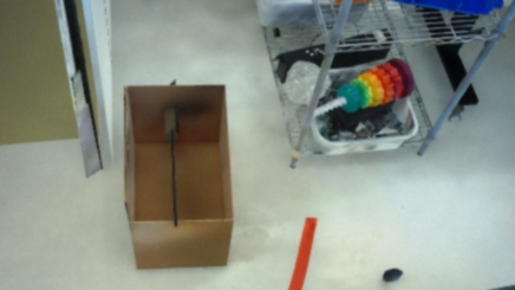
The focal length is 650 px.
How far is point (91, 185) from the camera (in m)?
2.34
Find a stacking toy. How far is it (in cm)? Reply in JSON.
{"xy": [398, 85], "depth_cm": 223.7}
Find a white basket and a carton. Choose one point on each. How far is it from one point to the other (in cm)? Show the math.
White basket: pixel (393, 123), depth ~ 228.7 cm
Carton: pixel (188, 189), depth ~ 218.2 cm
Offset across the image ~ 75.1 cm
Depth offset = 228.7 - 218.2 = 10.5 cm
Total distance = sqrt(offset across the image**2 + depth offset**2) = sqrt(75.1**2 + 10.5**2) = 75.8 cm
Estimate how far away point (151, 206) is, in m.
2.14
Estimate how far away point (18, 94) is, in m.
2.53
